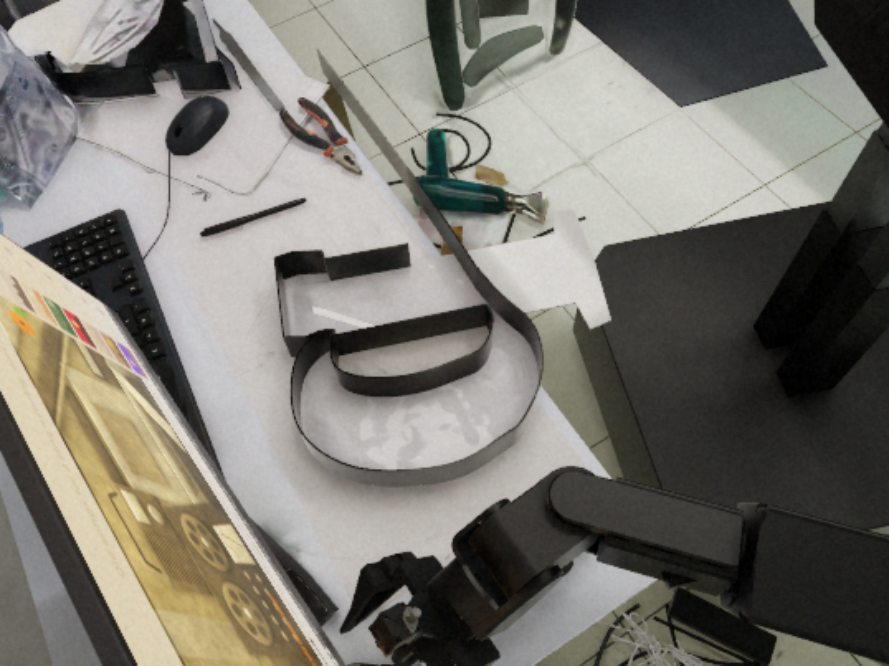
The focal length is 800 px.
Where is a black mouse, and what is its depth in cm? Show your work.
Location: (200, 114)
Endpoints: (170, 150), (221, 99)
Size in pixels = √((221 − 170)² + (150 − 99)²) = 72 px
Real size ≈ 10.3 cm
Distance from the camera = focal length × real size / size in pixels = 800 × 10.3 / 72 = 114.4 cm
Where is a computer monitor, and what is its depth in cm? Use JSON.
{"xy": [133, 597], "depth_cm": 42.3}
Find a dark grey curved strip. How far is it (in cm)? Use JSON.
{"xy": [382, 366], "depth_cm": 90.4}
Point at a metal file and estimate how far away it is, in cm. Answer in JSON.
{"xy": [235, 53], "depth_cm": 120.0}
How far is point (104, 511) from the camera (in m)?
0.472
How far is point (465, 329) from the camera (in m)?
0.922
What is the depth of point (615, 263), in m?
1.530
